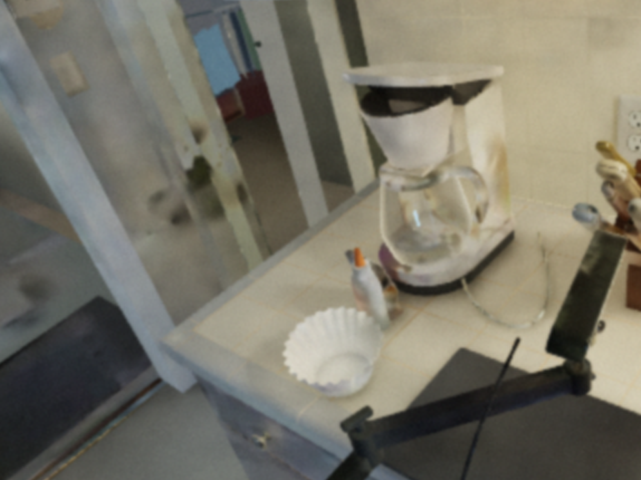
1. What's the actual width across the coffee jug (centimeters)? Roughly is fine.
About 17 centimetres.
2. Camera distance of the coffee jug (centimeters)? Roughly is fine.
About 94 centimetres.
